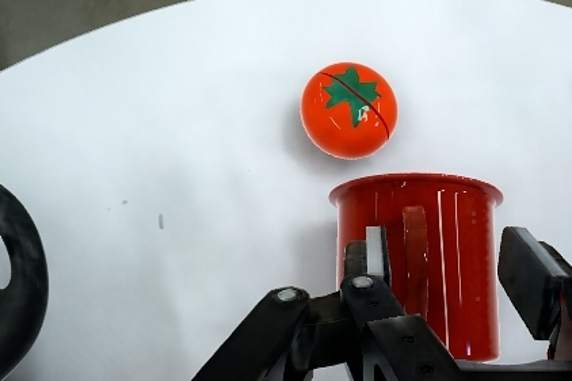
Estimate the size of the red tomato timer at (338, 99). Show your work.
Real span ≈ 5.7 cm
Opposite edges: (314, 75), (383, 144)
Span in pixels = √((383 - 314)² + (144 - 75)²) = 98 px
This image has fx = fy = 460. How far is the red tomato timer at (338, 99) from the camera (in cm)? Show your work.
Depth = focal length · real span / span in pixels = 460 · 5.7 / 98 = 26.8 cm
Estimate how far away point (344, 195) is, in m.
0.231
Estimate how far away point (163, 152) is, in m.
0.290
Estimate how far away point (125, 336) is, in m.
0.257
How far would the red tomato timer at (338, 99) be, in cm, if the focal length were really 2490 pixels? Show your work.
Depth = focal length · real span / span in pixels = 2490 · 5.7 / 98 = 144.8 cm
